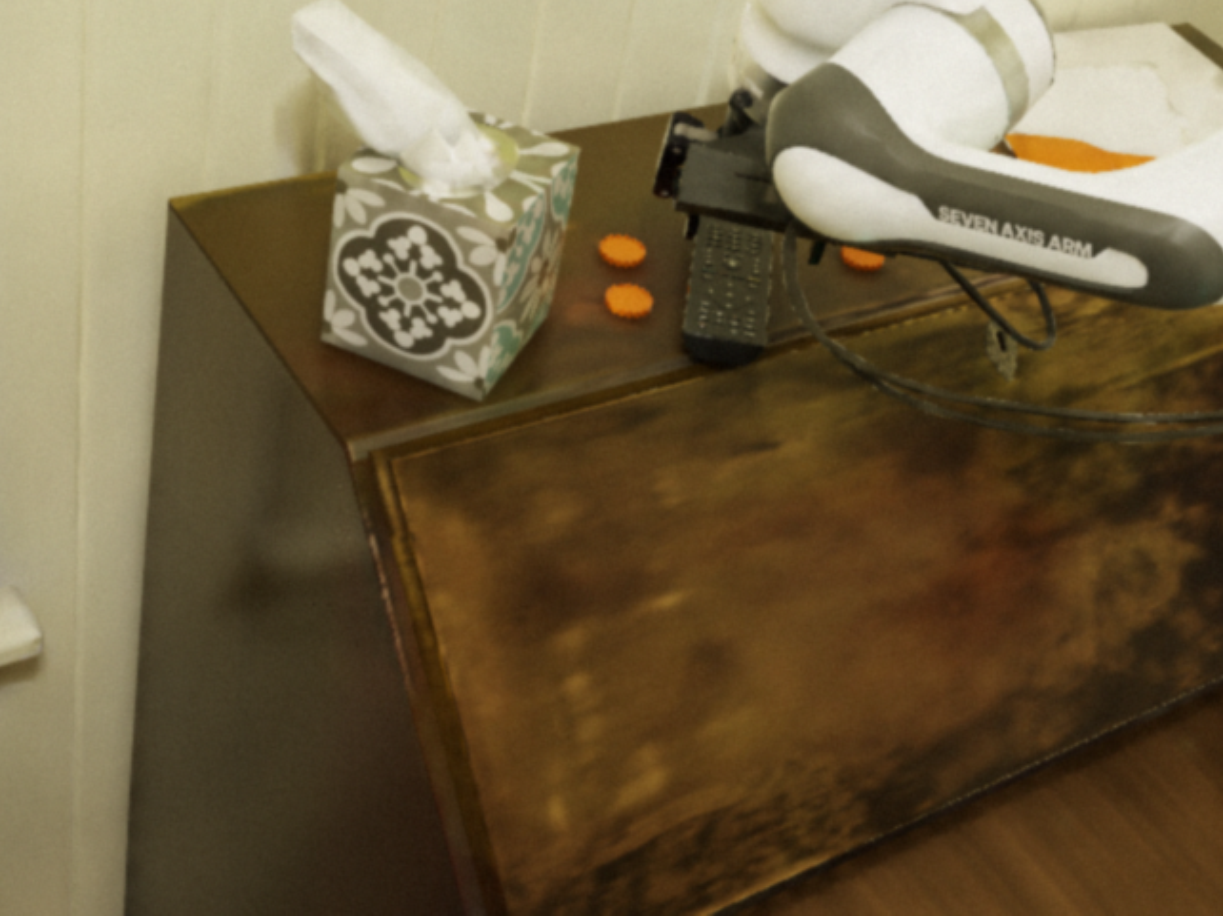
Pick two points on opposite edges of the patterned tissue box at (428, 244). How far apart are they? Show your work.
Actual span ≈ 14.6 cm
Endpoints: (331, 225), (558, 271)
Span in pixels = √((558 − 331)² + (271 − 225)²) = 232 px
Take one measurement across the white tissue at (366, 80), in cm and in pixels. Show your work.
Actual span ≈ 10.2 cm
Endpoints: (291, 16), (427, 133)
Span in pixels = √((427 − 291)² + (133 − 16)²) = 179 px
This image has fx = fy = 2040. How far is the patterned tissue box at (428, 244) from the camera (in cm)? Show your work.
Distance = focal length × actual span / span in pixels = 2040 × 14.6 / 232 = 128.4 cm
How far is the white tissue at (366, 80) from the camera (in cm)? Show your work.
Distance = focal length × actual span / span in pixels = 2040 × 10.2 / 179 = 116.2 cm
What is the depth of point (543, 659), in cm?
124.6
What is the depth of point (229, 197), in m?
1.374
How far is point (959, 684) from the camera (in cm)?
142.7
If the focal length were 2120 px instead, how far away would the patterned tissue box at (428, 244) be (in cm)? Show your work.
Distance = focal length × actual span / span in pixels = 2120 × 14.6 / 232 = 133.4 cm
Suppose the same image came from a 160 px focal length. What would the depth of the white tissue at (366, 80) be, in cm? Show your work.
Distance = focal length × actual span / span in pixels = 160 × 10.2 / 179 = 9.1 cm
